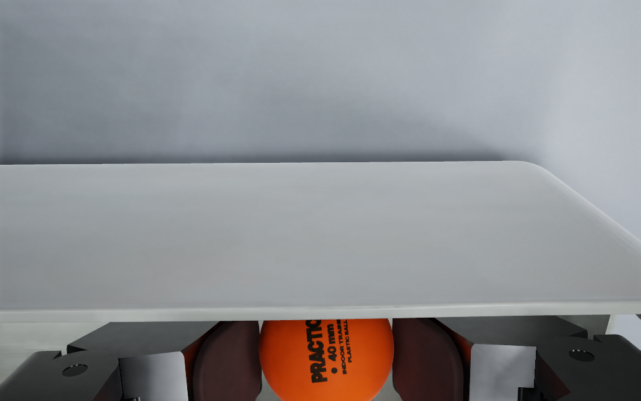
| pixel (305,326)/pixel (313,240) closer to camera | Pixel (313,240). |
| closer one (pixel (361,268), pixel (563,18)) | Pixel (361,268). |
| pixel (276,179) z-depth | 15.3 centimeters. |
